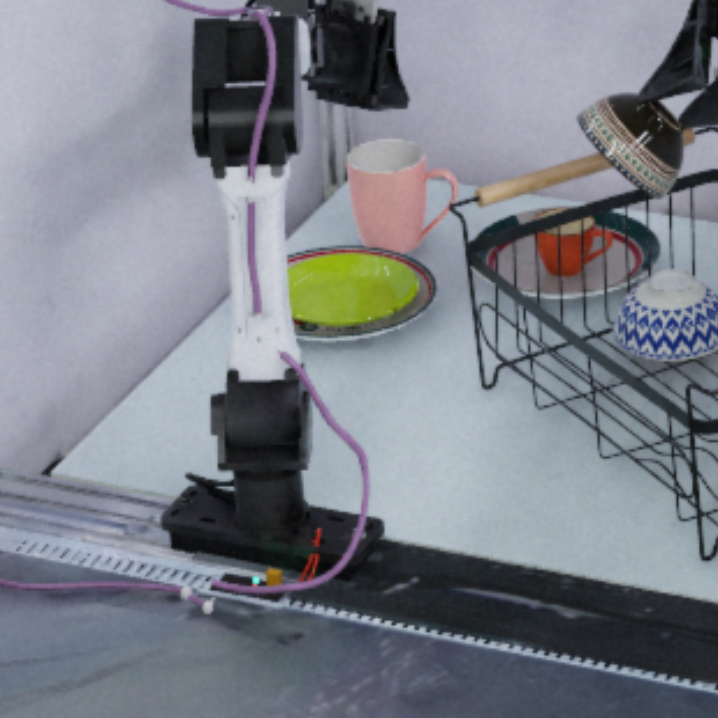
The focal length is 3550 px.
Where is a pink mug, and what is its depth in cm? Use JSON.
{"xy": [378, 186], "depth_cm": 368.4}
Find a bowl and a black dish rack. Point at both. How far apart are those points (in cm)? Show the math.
Bowl: pixel (619, 123), depth ≈ 330.1 cm
Black dish rack: pixel (526, 186), depth ≈ 342.8 cm
Gap in the image plane ≈ 10.1 cm
Depth gap = 342.8 - 330.1 = 12.7 cm
Straight-line distance = √(gap in the image plane² + depth gap²) = √(10.1² + 12.7²) = 16.2 cm
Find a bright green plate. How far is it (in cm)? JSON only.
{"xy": [316, 295], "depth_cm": 363.8}
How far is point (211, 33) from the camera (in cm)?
311.8
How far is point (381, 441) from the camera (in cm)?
338.9
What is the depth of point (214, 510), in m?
3.23
